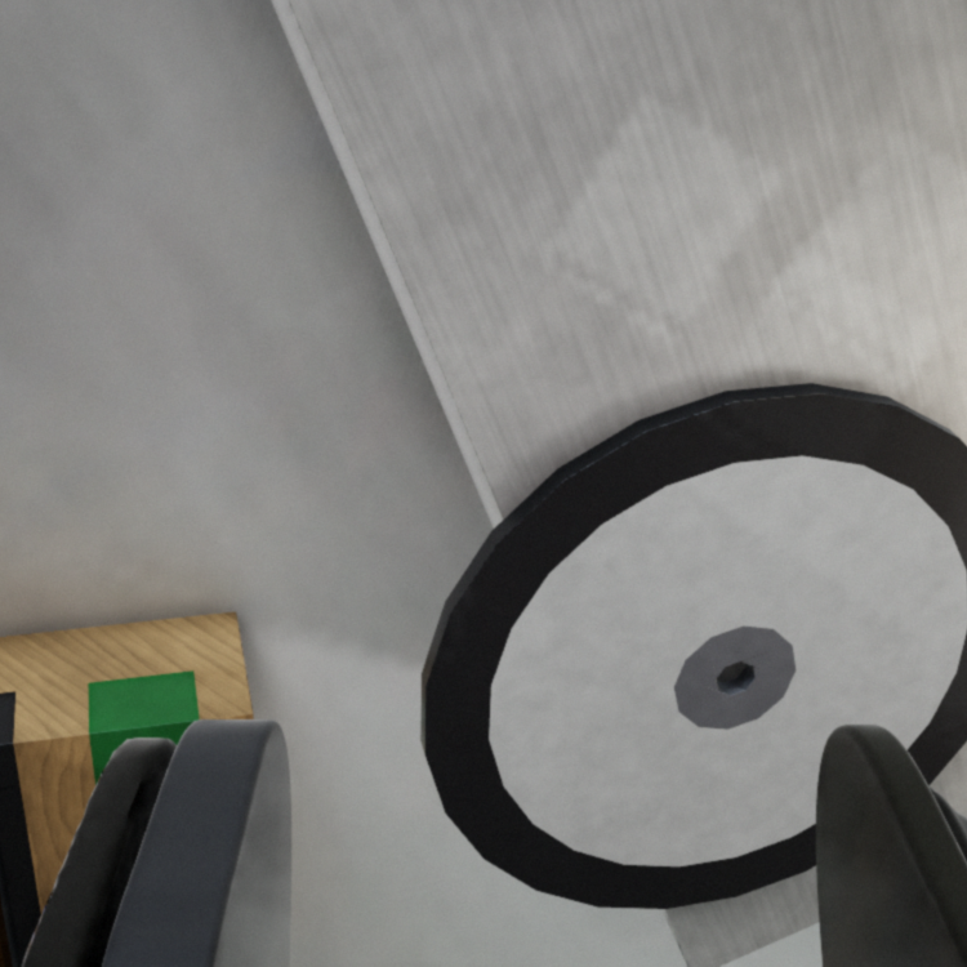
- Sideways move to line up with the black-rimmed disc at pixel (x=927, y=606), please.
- Something like 0.081 m right.
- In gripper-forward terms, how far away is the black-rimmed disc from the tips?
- Around 0.102 m forward.
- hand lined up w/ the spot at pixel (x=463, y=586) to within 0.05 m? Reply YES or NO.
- NO
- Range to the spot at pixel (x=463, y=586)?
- About 0.245 m.
